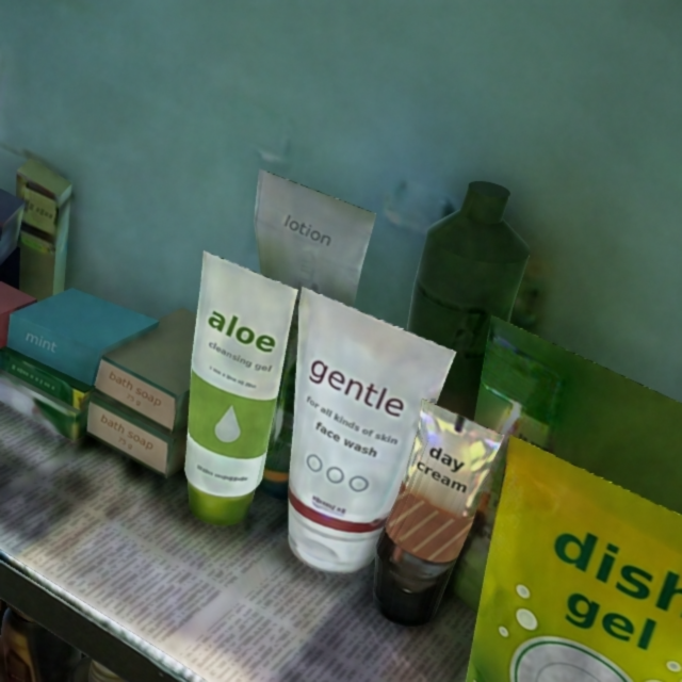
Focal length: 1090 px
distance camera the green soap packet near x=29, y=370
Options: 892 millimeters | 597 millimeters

597 millimeters

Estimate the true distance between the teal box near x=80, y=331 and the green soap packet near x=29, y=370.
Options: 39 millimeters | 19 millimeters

39 millimeters

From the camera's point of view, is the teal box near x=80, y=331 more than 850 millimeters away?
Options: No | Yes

No

